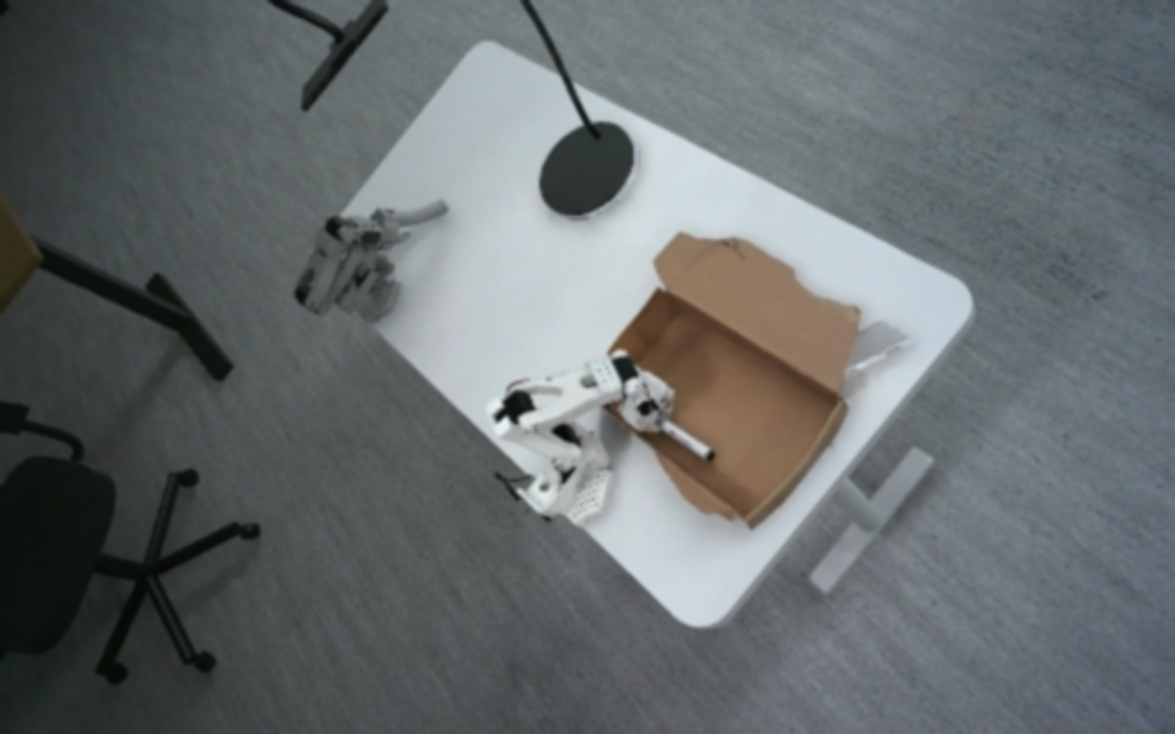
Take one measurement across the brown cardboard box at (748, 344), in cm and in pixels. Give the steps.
Real size ≈ 30.5 cm
Endpoints: (657, 458), (798, 282)
Size in the image = √((798 - 657)² + (458 - 282)²) = 226 px
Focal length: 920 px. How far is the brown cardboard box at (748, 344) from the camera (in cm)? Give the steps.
Depth = focal length × real size / size in the image = 920 × 30.5 / 226 = 124.2 cm
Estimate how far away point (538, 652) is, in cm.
207.4
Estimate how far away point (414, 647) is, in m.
2.24
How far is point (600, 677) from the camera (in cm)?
198.2
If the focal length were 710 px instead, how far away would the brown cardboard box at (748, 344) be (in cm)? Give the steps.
Depth = focal length × real size / size in the image = 710 × 30.5 / 226 = 95.8 cm
